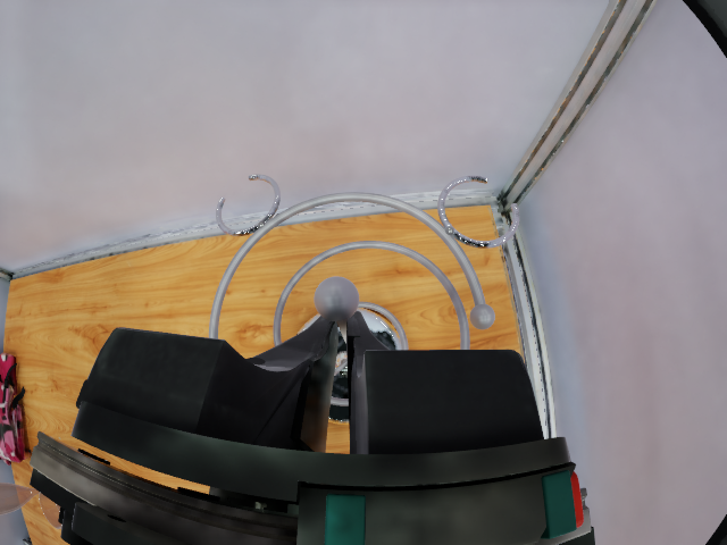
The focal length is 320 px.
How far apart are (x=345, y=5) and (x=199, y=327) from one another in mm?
423

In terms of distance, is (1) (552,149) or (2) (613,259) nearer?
(2) (613,259)

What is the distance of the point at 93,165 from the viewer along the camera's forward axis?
0.28 m

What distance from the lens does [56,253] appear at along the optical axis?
17.63 inches

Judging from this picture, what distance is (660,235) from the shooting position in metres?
0.20

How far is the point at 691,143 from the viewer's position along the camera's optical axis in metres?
0.14

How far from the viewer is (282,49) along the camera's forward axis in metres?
0.21

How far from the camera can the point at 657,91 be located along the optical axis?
6.10 inches

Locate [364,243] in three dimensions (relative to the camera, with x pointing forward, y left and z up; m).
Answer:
(0.224, 0.000, 0.021)

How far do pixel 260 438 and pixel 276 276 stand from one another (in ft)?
1.29

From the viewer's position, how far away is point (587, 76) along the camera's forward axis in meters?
0.22

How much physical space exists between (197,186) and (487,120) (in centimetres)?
38.1

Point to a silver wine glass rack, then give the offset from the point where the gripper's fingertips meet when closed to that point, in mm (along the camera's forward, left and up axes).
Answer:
(487, 317), offset (-3, -67, -4)

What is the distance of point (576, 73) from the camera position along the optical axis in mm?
231

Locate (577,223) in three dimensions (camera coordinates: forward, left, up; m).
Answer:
(0.326, -0.265, 0.061)

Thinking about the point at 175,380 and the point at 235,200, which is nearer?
the point at 175,380

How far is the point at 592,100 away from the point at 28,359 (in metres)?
1.04

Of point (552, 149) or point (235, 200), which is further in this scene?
point (235, 200)
